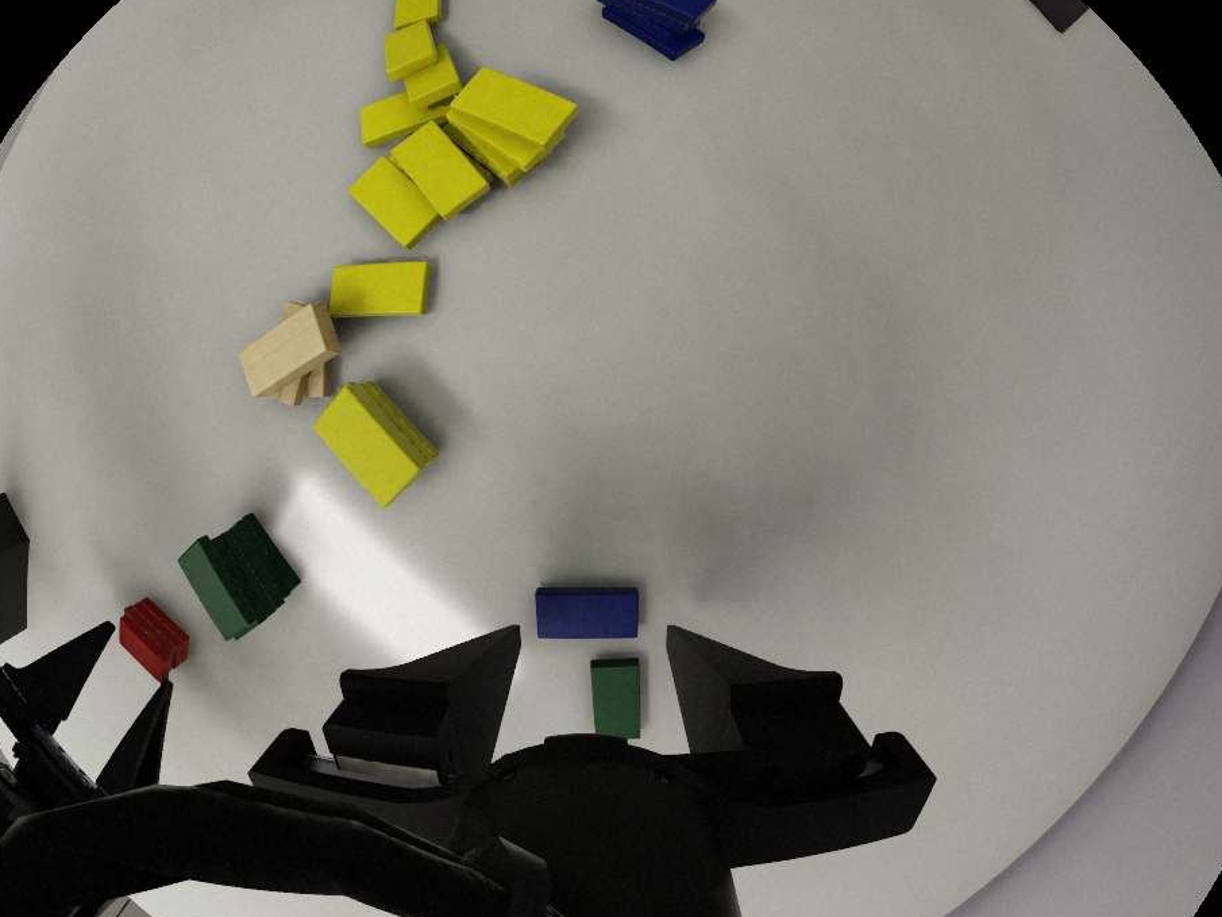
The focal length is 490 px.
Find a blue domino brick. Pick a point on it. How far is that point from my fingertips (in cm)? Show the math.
Where the fingertips would meet: at (593, 636), depth ≈ 18.7 cm
Blue domino brick: at (598, 615), depth ≈ 19.8 cm
Ahead = object depth - fingertip depth = 19.8 - 18.7 = 1.1 cm
Right of the fingertips ≈ 0.2 cm
Down from the fingertips ≈ -0.6 cm
Total distance = √(ahead² + right² + down²) = √(1.1² + 0.2² + (-0.6)²) = 1.3 cm
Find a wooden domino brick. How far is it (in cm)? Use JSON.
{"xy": [288, 354], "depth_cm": 14.9}
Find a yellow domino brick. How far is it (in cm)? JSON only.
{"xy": [342, 424], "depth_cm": 15.6}
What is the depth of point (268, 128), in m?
0.143
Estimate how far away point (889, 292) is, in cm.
16.9
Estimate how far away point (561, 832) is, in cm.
6.4
